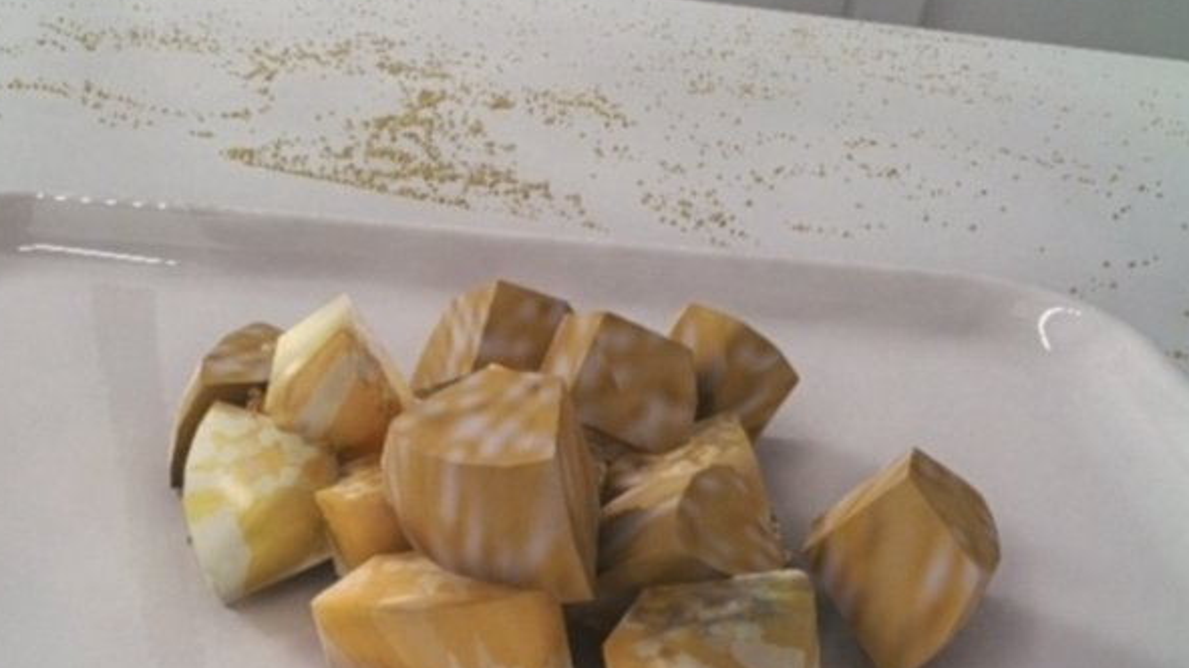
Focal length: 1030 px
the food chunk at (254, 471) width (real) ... 0.7 inches.
